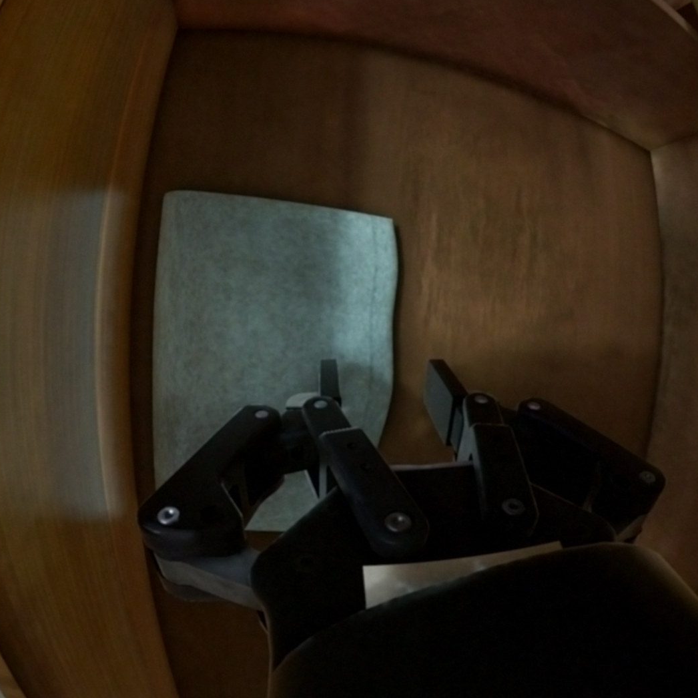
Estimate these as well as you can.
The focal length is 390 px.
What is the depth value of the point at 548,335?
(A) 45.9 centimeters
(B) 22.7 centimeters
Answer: (B) 22.7 centimeters
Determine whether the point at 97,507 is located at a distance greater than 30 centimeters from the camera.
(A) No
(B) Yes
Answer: (A) No
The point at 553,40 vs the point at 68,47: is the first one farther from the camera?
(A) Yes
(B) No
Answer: (A) Yes
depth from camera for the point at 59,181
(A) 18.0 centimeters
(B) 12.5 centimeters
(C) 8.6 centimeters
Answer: (C) 8.6 centimeters
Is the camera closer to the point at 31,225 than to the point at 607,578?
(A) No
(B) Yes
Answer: (A) No
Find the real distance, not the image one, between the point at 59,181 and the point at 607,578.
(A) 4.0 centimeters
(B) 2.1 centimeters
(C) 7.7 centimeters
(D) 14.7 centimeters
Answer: (D) 14.7 centimeters
